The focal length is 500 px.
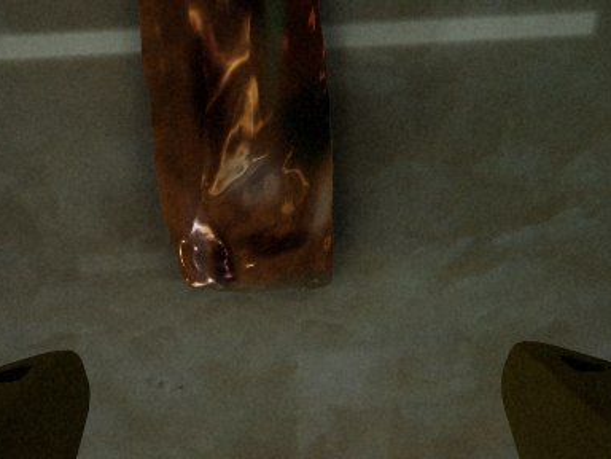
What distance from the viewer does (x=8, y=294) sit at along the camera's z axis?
0.619 ft

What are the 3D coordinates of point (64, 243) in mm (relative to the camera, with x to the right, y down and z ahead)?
(-88, 5, 181)

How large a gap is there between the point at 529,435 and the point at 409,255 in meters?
0.11

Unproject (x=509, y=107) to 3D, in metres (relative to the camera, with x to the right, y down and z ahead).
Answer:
(0.068, -0.041, 0.169)

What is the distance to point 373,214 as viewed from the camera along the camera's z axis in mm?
184

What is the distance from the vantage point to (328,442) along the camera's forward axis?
23.4cm

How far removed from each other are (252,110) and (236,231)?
38mm

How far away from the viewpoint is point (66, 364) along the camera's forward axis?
0.09 metres

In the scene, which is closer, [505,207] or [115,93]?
[115,93]

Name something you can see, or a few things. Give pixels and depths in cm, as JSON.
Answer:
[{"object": "brown shiny snack bag", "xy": [250, 77], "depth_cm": 13.1}]

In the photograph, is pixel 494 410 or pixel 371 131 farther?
pixel 494 410

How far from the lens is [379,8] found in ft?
0.50

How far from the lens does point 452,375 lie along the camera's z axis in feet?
0.72

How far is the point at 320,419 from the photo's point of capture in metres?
0.23

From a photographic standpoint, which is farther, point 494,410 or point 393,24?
point 494,410

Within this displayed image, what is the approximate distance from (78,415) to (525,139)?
6.22 inches

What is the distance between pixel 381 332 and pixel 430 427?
2.45 inches

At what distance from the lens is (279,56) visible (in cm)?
13.4
